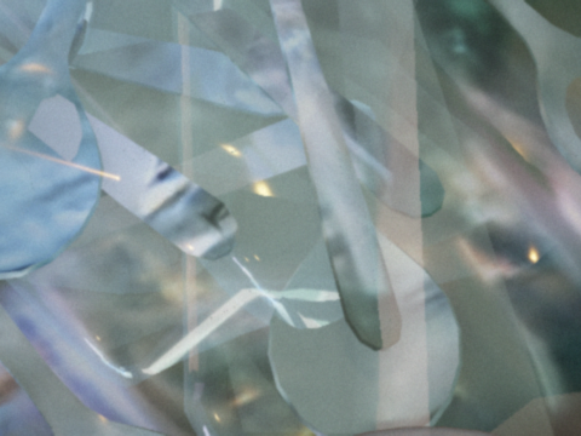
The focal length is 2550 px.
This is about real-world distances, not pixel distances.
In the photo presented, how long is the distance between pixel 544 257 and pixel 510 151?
27 mm

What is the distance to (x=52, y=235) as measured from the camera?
534 millimetres

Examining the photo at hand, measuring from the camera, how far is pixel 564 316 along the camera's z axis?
54.5 cm

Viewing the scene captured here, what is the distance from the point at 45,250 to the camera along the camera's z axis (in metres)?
0.53

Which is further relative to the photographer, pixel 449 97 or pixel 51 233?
pixel 449 97

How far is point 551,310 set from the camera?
0.55 m

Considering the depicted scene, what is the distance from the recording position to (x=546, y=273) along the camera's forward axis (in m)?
0.55

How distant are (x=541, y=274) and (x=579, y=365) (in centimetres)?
2.3

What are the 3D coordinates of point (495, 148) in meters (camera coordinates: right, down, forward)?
(0.046, -0.015, 0.566)

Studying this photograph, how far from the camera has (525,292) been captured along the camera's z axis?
0.55 m

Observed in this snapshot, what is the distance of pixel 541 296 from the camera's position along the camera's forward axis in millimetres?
547

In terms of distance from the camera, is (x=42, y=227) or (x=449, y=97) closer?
(x=42, y=227)

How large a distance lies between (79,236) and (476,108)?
98 millimetres

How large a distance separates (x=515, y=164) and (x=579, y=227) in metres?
0.02

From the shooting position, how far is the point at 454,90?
573 mm

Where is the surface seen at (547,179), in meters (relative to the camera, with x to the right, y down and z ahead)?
(0.057, -0.008, 0.563)

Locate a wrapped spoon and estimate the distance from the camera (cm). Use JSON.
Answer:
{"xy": [380, 47], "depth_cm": 56.0}
